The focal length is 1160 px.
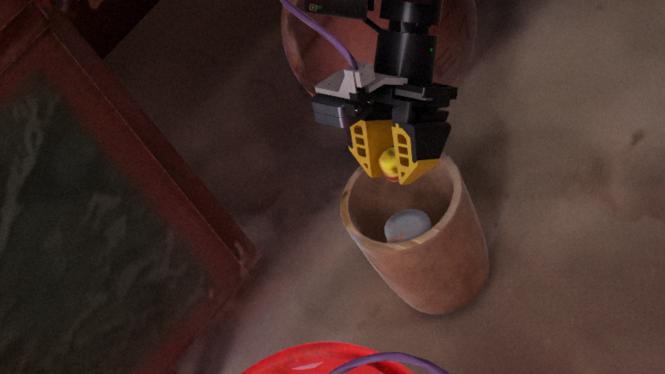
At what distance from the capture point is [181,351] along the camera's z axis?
3.856 ft

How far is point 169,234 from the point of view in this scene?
1088mm

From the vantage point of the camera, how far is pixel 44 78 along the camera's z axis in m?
0.910

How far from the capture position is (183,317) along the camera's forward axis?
1154 millimetres

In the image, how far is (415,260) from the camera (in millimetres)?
1151

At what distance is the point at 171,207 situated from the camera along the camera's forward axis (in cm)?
107.5

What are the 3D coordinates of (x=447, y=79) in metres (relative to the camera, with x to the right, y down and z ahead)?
(0.132, -0.124, 1.334)

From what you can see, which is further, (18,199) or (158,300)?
(158,300)

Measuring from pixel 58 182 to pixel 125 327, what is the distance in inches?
7.71

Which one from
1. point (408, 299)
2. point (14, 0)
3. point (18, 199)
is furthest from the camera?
point (408, 299)

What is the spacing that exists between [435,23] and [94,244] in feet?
1.214

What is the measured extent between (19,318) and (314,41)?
1.579 ft

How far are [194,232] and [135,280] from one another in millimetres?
74

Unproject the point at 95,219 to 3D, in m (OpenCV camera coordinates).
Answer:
(-0.207, 0.028, 1.013)

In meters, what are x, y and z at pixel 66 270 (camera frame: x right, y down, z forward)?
(-0.233, 0.073, 1.014)

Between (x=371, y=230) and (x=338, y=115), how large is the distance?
23.8cm

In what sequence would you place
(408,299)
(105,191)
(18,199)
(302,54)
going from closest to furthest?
(18,199), (105,191), (408,299), (302,54)

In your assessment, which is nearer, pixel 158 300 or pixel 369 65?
pixel 369 65

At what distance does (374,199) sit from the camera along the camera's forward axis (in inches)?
48.56

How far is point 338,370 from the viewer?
2.702 feet

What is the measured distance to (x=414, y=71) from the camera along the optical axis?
42.08 inches

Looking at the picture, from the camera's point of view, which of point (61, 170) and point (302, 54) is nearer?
point (61, 170)

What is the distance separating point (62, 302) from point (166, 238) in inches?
4.59
